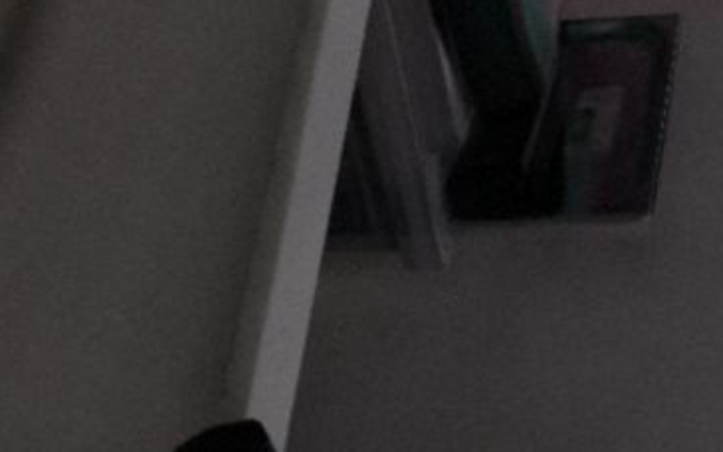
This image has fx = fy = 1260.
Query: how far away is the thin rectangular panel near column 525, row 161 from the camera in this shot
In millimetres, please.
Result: 871
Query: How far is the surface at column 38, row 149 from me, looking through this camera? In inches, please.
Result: 7.5
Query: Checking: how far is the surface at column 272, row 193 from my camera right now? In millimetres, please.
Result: 142
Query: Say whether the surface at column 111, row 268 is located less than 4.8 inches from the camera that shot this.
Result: No
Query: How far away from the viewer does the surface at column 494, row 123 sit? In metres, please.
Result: 0.918
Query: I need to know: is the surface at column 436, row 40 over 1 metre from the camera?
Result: No
